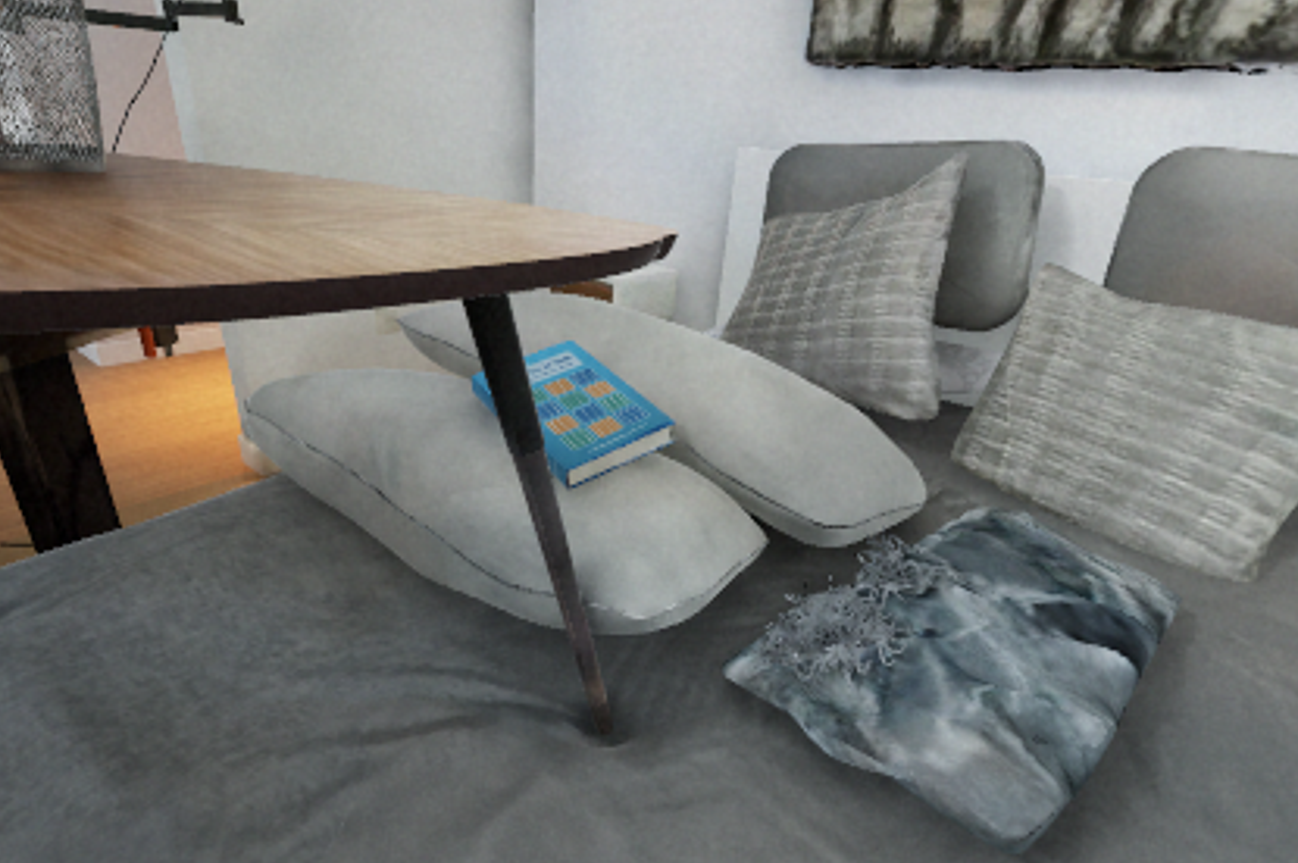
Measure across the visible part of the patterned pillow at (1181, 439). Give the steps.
Actual span ≈ 42.9 cm
Edges: (1154, 556), (1212, 312)
Span in pixels = √((1212 - 1154)² + (556 - 312)²) = 251 px
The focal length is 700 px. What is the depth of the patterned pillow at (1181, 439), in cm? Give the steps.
Depth = focal length × actual span / span in pixels = 700 × 42.9 / 251 = 119.6 cm
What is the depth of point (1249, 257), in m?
1.234
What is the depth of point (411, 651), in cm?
80.9
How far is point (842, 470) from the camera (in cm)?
96.9
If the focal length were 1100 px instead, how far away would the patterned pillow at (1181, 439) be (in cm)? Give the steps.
Depth = focal length × actual span / span in pixels = 1100 × 42.9 / 251 = 188.0 cm
